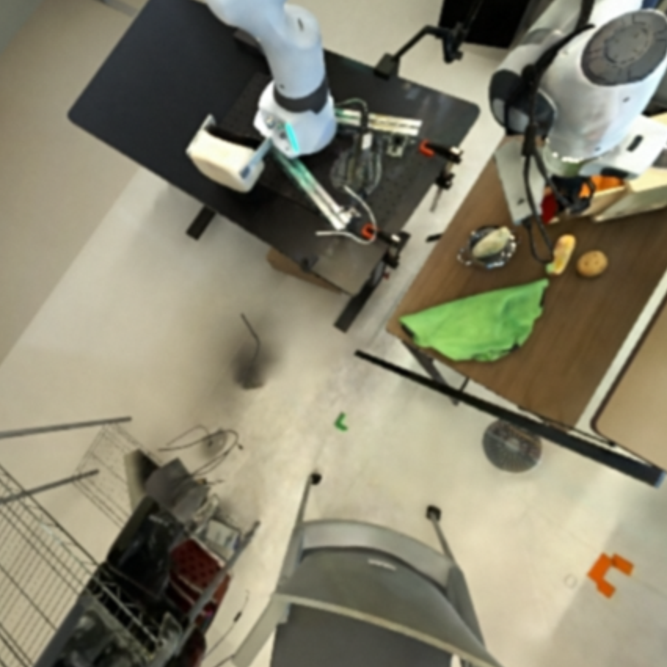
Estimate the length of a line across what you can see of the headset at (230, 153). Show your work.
Real size ≈ 18.6 cm
Endpoints: (194, 138), (263, 167)
Size in pixels = √((263 - 194)² + (167 - 138)²) = 75 px
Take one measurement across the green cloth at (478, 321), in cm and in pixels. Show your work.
Real size ≈ 15.4 cm
Endpoints: (472, 296), (489, 360)
Size in pixels = √((489 - 472)² + (360 - 296)²) = 66 px
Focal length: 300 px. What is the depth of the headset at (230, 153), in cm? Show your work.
Distance = focal length × real size / size in pixels = 300 × 18.6 / 75 = 74.4 cm
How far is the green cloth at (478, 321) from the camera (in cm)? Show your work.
Distance = focal length × real size / size in pixels = 300 × 15.4 / 66 = 70.0 cm
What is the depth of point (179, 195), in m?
1.786
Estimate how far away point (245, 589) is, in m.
1.363
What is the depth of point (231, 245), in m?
1.665
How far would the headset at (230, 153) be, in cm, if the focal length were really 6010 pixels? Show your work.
Distance = focal length × real size / size in pixels = 6010 × 18.6 / 75 = 1490.5 cm
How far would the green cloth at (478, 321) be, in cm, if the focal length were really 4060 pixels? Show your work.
Distance = focal length × real size / size in pixels = 4060 × 15.4 / 66 = 947.3 cm
